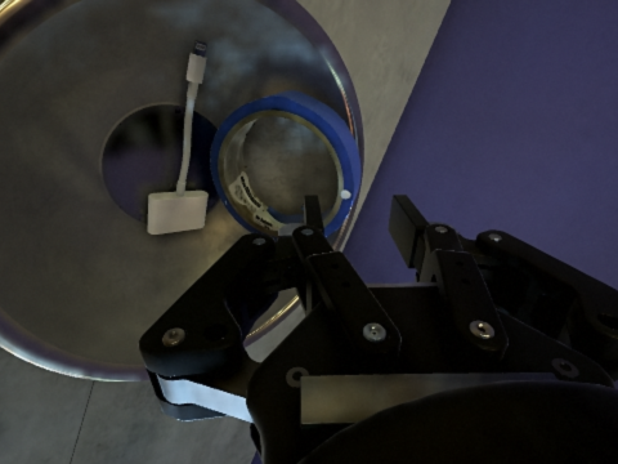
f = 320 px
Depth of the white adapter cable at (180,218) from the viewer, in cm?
I'd say 21.2 cm.
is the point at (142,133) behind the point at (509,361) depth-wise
yes
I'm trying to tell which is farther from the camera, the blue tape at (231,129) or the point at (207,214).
The point at (207,214) is the more distant one.
